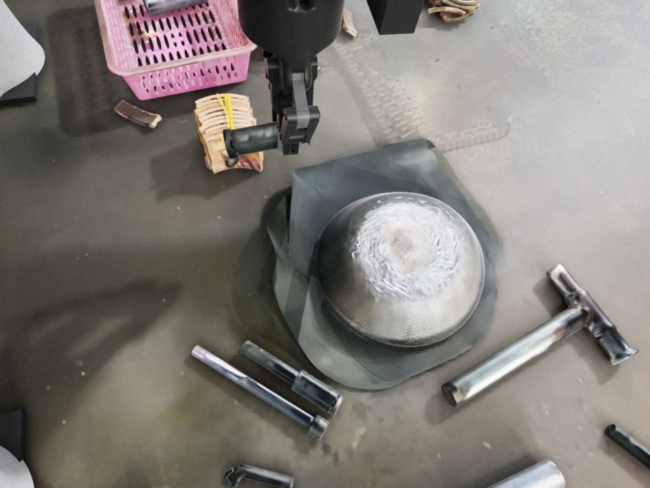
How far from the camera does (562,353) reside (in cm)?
49.3

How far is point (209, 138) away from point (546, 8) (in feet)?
2.325

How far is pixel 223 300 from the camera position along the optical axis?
1.624 ft

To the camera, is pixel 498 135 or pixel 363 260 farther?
pixel 498 135

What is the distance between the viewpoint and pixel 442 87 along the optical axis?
696 mm

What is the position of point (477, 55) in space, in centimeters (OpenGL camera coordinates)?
(26.0, 32.1, -74.2)

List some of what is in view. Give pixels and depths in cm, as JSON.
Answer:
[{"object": "grey steel hammer", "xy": [548, 332], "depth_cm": 47.5}, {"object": "short black cylinder", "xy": [246, 145], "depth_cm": 41.7}, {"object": "pink plastic basket", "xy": [241, 46], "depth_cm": 66.0}, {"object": "curved brown block", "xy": [132, 113], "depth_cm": 61.2}, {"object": "steel bolt", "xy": [253, 386], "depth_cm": 43.8}, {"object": "round grey metal dome", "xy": [415, 239], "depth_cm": 48.2}]

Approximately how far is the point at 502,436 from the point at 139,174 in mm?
528

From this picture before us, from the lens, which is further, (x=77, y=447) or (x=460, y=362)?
(x=460, y=362)

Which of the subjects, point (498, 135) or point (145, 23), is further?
point (145, 23)

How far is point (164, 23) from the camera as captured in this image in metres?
0.717

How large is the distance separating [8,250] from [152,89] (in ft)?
0.922

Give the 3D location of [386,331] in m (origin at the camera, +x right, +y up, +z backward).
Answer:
(0.065, -0.093, -0.463)

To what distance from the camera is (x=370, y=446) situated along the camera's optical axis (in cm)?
43.1

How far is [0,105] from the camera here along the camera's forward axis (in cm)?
60.8

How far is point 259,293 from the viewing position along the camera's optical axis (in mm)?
502

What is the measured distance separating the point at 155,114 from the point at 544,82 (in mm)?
615

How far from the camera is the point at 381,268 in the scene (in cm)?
46.2
